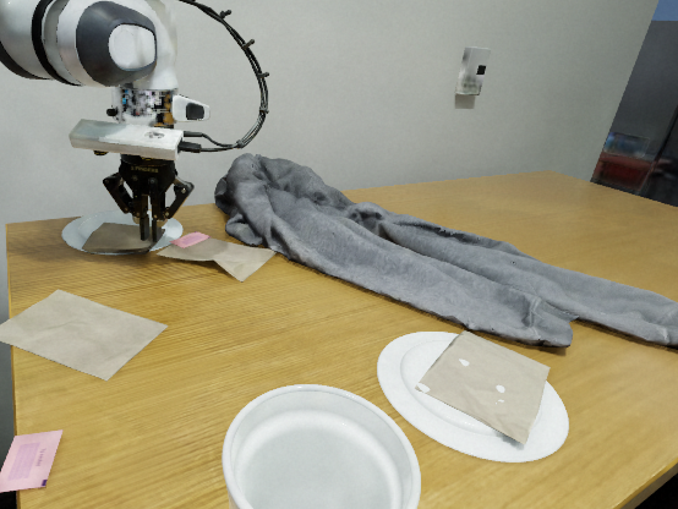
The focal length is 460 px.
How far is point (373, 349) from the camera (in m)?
0.526
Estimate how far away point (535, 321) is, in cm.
58.1
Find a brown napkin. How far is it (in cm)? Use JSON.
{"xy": [114, 244], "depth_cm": 69.3}
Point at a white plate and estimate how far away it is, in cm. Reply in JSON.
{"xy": [550, 436], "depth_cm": 42.3}
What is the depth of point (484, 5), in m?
1.256
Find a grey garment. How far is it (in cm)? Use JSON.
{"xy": [260, 195], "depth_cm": 79.1}
